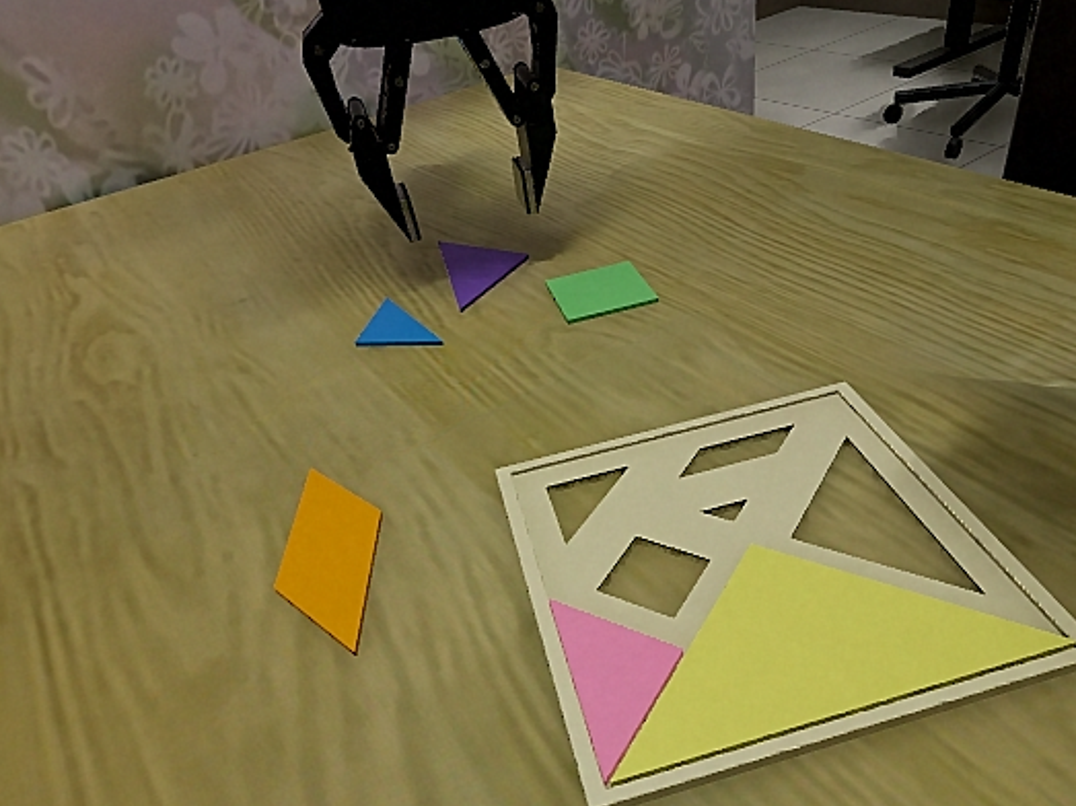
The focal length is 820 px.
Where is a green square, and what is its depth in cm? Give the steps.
Pixel: (612, 282)
Opposite edges: (555, 303), (643, 280)
Apparent size = sqrt((643 - 555)^2 + (303 - 280)^2) = 91 px
True size: about 4.3 cm
Depth = focal length * true size / apparent size = 820 * 4.3 / 91 = 38.7 cm
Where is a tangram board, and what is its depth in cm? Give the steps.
Pixel: (780, 504)
Opposite edges: (543, 644), (981, 522)
Apparent size = sqrt((981 - 543)^2 + (644 - 522)^2) = 455 px
True size: about 13.1 cm
Depth = focal length * true size / apparent size = 820 * 13.1 / 455 = 23.6 cm
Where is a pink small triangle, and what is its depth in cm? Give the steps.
Pixel: (601, 661)
Opposite edges: (576, 692), (680, 660)
Apparent size = sqrt((680 - 576)^2 + (692 - 660)^2) = 109 px
True size: about 2.8 cm
Depth = focal length * true size / apparent size = 820 * 2.8 / 109 = 21.1 cm
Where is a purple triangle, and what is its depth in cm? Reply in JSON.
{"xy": [480, 278], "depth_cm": 40.5}
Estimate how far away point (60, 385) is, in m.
0.377
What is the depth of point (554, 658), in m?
0.218
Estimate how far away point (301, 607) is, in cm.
24.7
